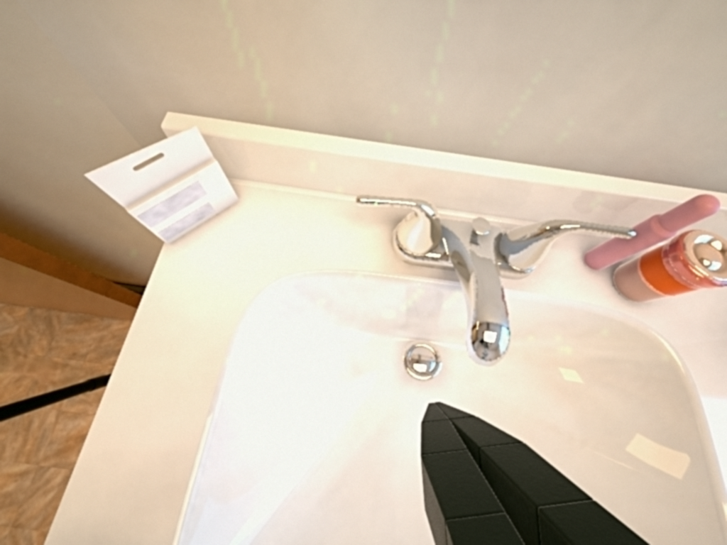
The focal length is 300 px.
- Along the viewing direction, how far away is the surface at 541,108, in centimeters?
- 23.7 centimeters.
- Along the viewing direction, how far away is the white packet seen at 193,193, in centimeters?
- 26.7 centimeters.
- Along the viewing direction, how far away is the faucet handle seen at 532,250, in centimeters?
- 26.7 centimeters.
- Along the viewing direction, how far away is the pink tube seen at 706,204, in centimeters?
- 21.2 centimeters.
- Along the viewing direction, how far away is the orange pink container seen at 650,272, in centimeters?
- 26.7 centimeters.
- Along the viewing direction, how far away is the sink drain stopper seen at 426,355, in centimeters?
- 40.2 centimeters.
